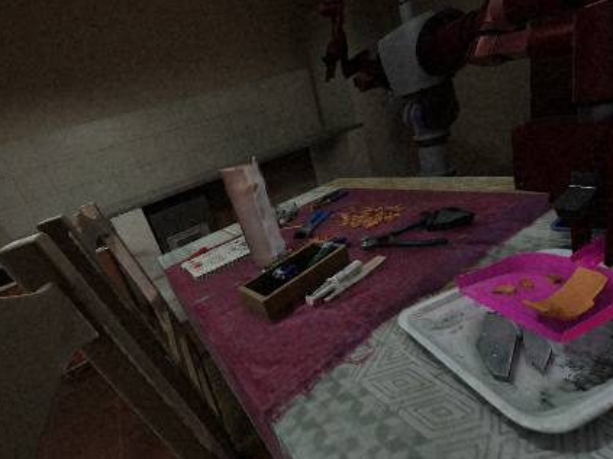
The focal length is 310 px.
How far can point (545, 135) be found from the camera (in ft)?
1.326

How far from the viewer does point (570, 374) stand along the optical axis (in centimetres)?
34.6

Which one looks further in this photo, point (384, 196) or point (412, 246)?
point (384, 196)

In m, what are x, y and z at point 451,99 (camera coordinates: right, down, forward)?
(0.474, -0.438, 1.153)

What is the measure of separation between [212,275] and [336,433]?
0.565 m

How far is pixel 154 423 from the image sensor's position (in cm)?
35.3

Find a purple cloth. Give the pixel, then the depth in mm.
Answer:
[236, 343], 512 mm

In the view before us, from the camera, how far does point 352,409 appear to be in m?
0.358

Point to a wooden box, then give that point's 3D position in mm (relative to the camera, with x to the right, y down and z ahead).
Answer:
(263,304), at (-83, 135, 537)

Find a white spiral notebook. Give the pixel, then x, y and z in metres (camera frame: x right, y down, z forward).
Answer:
[207, 261], at (-0.301, 0.098, 0.884)

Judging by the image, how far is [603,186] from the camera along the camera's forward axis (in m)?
0.373

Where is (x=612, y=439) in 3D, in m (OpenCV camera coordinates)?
(0.251, 0.178, 0.290)

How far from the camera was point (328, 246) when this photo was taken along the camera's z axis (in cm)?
68.2

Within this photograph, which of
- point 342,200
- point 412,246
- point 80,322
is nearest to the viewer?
point 80,322

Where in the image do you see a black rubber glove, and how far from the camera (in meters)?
[457, 219], 0.711 meters

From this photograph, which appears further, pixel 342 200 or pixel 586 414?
pixel 342 200

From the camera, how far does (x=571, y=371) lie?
0.351m

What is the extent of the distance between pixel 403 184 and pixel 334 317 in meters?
0.757

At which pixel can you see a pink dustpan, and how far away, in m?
[478,287], 0.451 m

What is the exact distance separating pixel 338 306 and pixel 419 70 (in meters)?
0.884

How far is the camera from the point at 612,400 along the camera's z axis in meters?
0.301

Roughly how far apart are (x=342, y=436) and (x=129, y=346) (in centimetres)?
26.1
